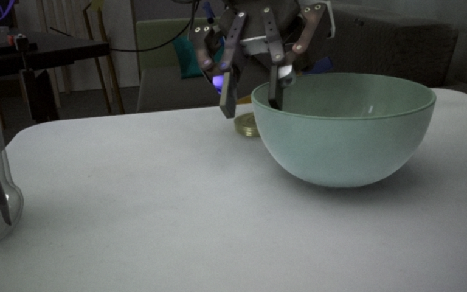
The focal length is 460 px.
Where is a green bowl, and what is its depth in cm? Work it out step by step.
Pixel: (322, 148)
Opposite edges: (258, 130), (426, 130)
Size in the image = 426 − 258 = 168 px
Actual size ≈ 12.7 cm
Depth = focal length × actual size ÷ size in the image = 460 × 12.7 ÷ 168 = 34.8 cm
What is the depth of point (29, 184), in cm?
42.5
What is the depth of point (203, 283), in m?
0.278
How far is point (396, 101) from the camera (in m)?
0.428
